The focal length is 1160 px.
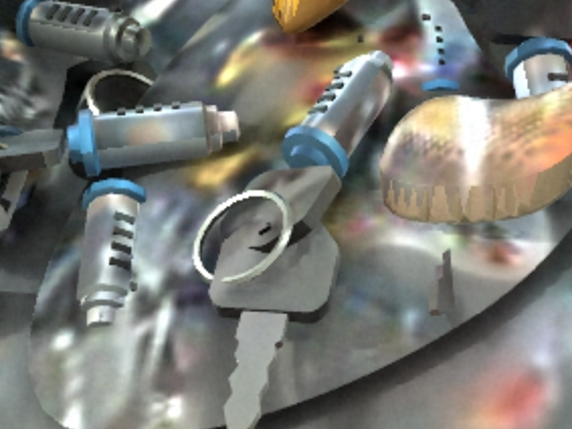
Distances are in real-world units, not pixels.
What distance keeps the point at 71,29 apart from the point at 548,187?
0.121m

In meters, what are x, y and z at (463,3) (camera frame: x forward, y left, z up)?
(0.265, -0.041, 0.048)

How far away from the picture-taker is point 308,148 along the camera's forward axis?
24.2 centimetres

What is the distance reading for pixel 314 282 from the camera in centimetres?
22.0

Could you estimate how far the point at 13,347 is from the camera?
0.795 feet

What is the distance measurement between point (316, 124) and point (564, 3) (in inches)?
2.63

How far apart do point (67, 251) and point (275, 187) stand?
1.84 inches

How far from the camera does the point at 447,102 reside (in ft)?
0.814

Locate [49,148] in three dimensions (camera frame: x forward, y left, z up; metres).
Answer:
(0.247, 0.050, 0.014)

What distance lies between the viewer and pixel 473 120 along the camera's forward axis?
24.1 cm

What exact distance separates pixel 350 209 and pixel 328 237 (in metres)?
0.021

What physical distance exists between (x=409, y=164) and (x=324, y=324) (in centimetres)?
3.9

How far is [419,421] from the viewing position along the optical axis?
222 mm

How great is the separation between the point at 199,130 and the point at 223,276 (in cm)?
4.2

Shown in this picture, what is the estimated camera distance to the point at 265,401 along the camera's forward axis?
22.1 cm

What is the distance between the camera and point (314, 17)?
10.80 inches

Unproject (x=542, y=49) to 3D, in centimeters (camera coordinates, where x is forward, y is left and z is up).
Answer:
(24.8, -5.5, 3.5)

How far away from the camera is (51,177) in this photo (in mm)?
271
